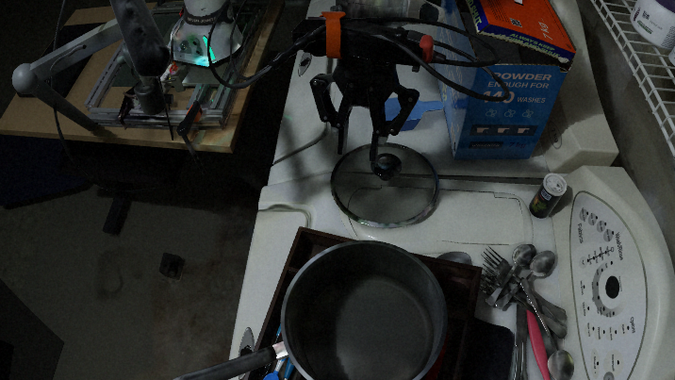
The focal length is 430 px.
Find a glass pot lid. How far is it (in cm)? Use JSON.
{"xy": [379, 184], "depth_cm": 72.5}
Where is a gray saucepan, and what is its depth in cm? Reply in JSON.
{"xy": [365, 333], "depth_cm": 55.2}
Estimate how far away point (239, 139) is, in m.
1.03
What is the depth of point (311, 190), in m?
0.76
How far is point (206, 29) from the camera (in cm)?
97.7
